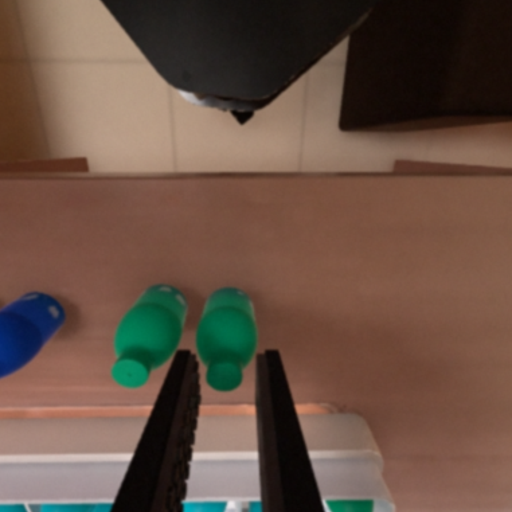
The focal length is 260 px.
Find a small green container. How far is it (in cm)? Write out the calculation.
Location: (234, 316)
Endpoints: (227, 287), (227, 390)
Size in the image = 390 - 287 = 103 px
Real size: about 4.2 cm
Depth = focal length * real size / size in the image = 260 * 4.2 / 103 = 10.6 cm
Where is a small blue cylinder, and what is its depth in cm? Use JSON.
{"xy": [18, 333], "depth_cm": 10.1}
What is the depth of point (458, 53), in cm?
35.1
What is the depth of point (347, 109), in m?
0.701
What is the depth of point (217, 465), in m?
0.130
